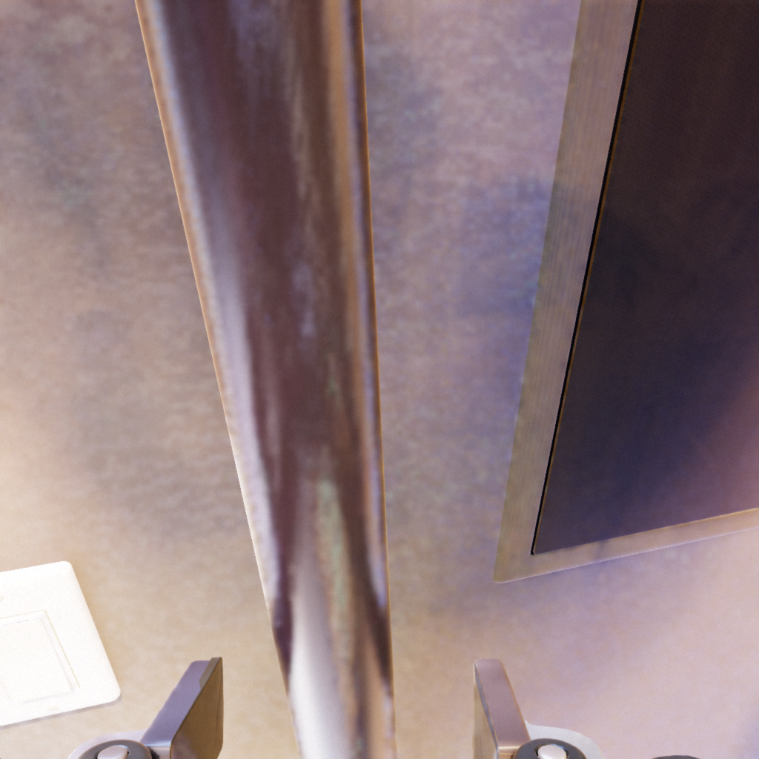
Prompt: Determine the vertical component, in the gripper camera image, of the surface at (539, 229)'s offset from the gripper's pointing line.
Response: Offset is 12.6 centimeters up.

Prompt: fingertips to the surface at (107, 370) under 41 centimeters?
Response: yep

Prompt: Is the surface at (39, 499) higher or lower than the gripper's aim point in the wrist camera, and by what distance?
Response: Around 1.4 centimeters up, I think.

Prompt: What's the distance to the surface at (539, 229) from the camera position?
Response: That's 29.3 centimeters.

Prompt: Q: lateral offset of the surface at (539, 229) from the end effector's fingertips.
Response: Should be 7.2 centimeters to the right.

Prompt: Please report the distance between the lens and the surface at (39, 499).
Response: The camera is 31.1 centimeters from the surface at (39, 499).

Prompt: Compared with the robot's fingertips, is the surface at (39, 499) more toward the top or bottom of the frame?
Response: The surface at (39, 499) is nearer the top of the frame than the robot's fingertips.

